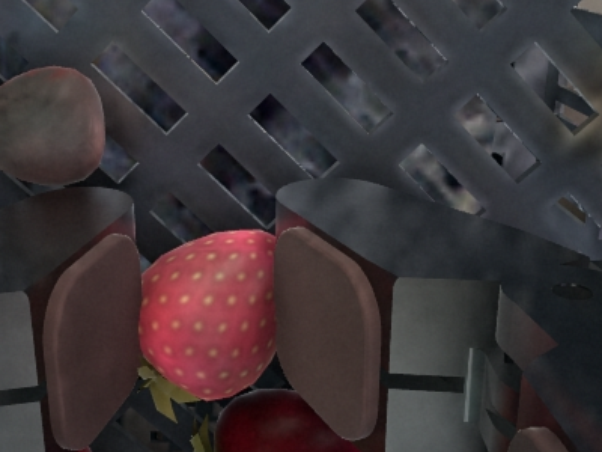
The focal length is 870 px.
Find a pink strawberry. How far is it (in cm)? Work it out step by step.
Location: (191, 290)
Edges: (206, 236), (206, 400)
Apparent span = 400 − 236 = 164 px
True span ≈ 2.9 cm
Distance = focal length × true span / apparent span = 870 × 2.9 / 164 = 15.4 cm
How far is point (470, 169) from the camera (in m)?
0.179
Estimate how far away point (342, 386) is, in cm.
13.5
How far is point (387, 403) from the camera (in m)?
0.127
